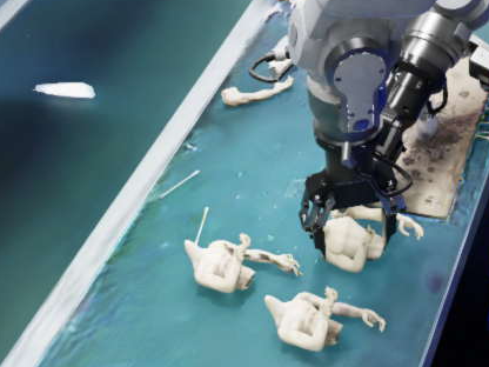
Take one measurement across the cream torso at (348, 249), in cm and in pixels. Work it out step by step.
Real size ≈ 5.3 cm
Edge pixels: (340, 268), (359, 226)
Apparent size = √((359 − 340)² + (268 − 226)²) = 46 px
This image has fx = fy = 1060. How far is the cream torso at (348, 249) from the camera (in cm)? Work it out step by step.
Distance from the camera = focal length × real size / apparent size = 1060 × 5.3 / 46 = 122.1 cm
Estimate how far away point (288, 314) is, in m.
1.110
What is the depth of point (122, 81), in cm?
155.8
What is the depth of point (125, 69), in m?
1.581
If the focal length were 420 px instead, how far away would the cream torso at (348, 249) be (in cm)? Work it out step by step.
Distance from the camera = focal length × real size / apparent size = 420 × 5.3 / 46 = 48.4 cm
